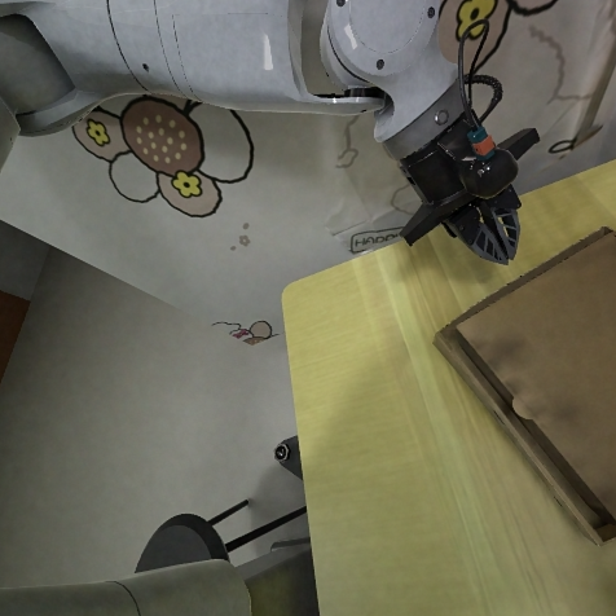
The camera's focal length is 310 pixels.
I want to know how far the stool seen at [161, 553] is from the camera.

796 mm.

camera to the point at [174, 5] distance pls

Around 222 mm.

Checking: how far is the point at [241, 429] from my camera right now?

Estimated at 1376 mm.

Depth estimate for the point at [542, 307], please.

Looks like 341 mm.

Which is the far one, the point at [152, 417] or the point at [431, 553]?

Farther: the point at [152, 417]

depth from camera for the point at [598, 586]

276 mm.

